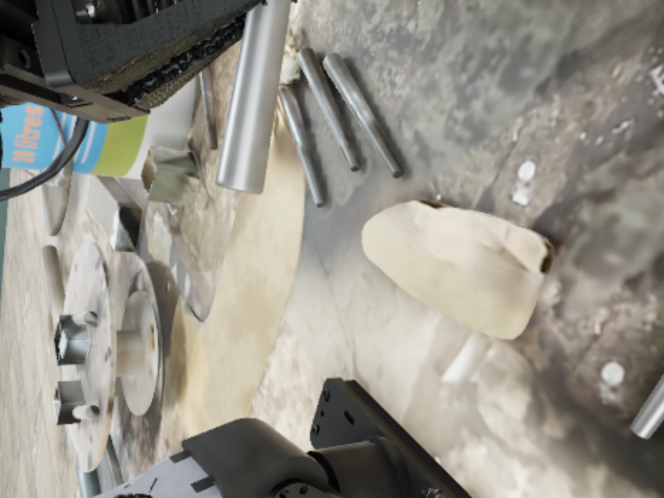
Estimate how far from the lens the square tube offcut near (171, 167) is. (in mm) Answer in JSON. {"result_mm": 806}
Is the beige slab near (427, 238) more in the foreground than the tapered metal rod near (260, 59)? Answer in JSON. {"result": false}
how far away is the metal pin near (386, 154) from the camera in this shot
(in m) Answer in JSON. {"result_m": 0.462}
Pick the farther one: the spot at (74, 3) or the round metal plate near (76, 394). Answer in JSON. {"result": "round metal plate near (76, 394)"}
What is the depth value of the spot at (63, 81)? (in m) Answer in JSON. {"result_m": 0.194}
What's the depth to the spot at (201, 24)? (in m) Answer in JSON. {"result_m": 0.203}
